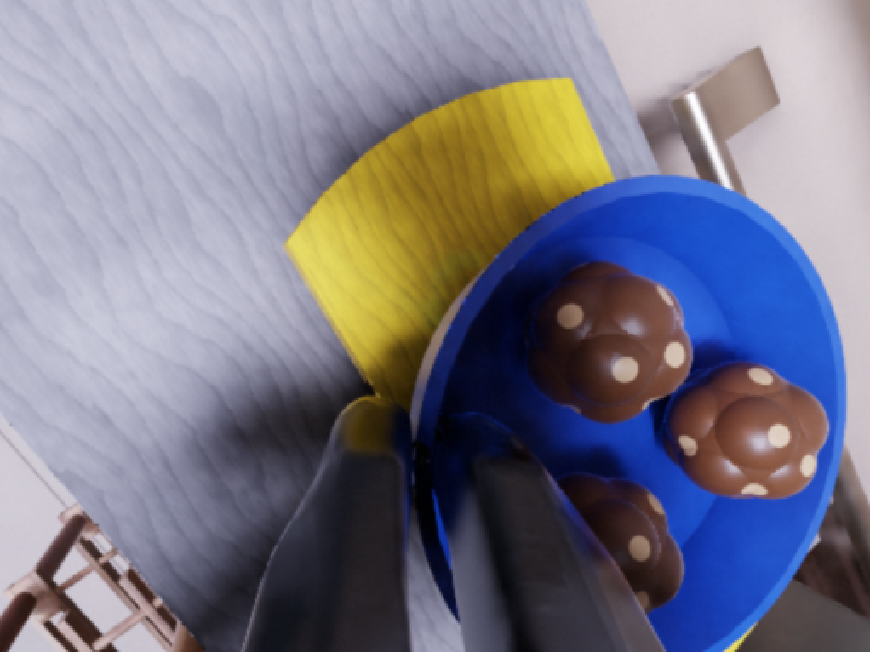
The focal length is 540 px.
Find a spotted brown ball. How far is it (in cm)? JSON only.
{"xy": [583, 341], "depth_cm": 9.4}
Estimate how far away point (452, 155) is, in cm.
13.6
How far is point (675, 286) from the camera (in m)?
0.128
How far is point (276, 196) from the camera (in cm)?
13.6
